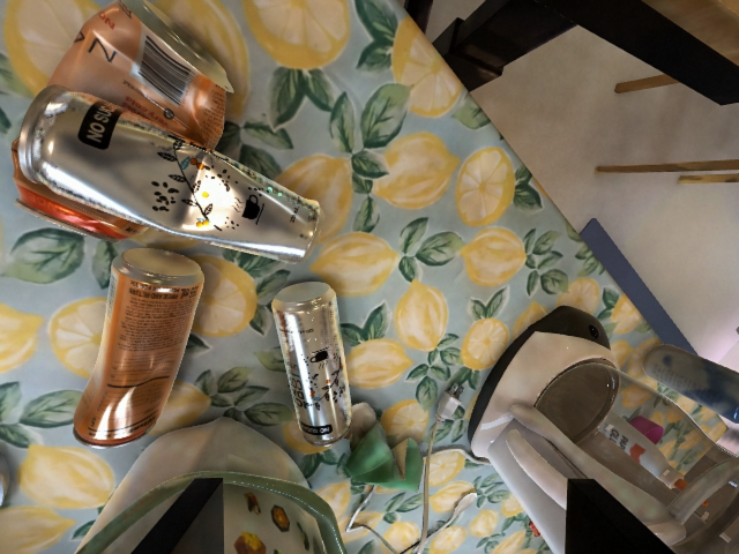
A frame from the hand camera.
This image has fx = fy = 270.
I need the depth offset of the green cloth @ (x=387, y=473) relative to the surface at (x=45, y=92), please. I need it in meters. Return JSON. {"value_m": 0.211}
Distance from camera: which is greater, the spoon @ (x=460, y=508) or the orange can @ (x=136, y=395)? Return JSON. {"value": "spoon"}
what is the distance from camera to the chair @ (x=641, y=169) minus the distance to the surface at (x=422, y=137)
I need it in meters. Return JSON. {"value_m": 0.886}
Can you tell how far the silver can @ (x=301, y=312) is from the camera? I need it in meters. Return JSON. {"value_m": 0.218}
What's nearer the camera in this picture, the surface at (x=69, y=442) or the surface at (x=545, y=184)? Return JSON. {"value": "surface at (x=69, y=442)"}
